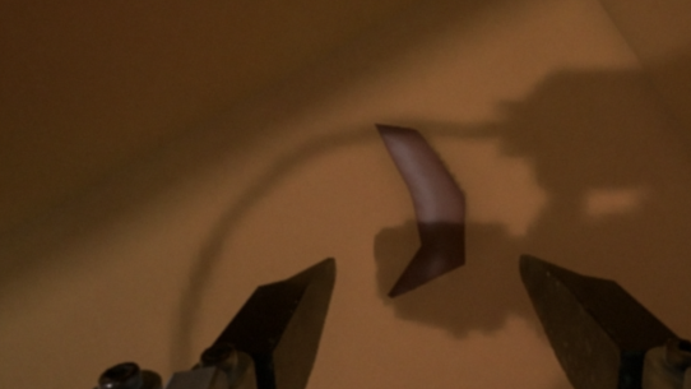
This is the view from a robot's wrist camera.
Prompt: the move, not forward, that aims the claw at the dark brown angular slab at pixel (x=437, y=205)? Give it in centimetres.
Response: 0.5 right and 1.2 up

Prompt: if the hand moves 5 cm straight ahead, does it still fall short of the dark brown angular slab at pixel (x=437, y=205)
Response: No

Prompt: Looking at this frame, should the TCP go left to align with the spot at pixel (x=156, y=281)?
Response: Yes

